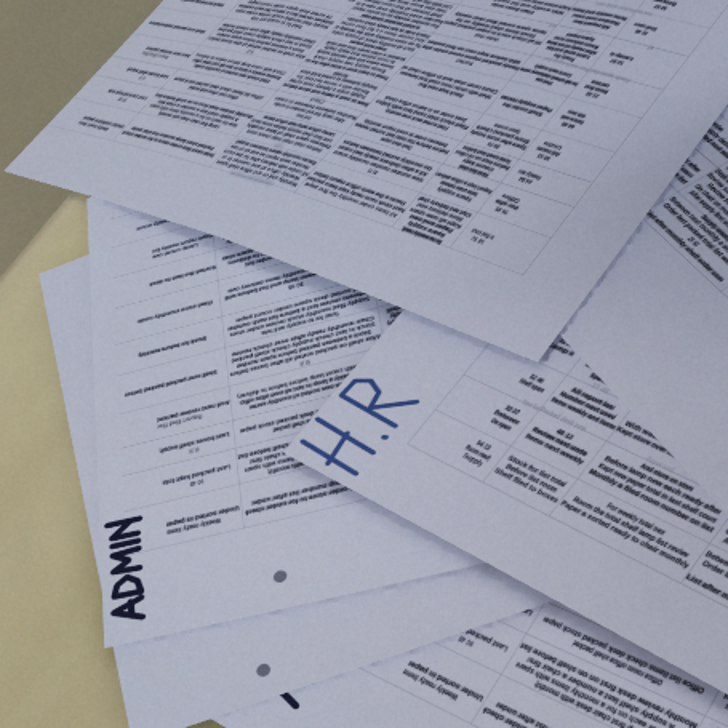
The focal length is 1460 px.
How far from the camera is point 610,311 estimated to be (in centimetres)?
49.3

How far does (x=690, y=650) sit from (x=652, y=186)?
17.5 cm

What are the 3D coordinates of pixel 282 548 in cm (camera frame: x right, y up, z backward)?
(-2.6, -6.0, -47.1)

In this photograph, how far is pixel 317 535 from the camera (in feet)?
1.545

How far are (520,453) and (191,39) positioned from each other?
0.274 m

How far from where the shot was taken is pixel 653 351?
0.480 metres

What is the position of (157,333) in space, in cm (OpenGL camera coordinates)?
(-7.7, 1.1, -54.0)

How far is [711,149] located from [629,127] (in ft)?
0.098

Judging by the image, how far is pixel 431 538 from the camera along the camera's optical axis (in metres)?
0.461

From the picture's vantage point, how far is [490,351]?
49.5cm

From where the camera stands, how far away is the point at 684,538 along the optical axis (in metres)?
0.438

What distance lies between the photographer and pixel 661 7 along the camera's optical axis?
1.880 feet

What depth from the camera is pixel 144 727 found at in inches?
17.45

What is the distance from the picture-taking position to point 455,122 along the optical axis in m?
0.560

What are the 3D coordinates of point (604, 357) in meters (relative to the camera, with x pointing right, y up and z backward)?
(0.077, 0.001, -0.482)

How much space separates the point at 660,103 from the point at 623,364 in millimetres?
114
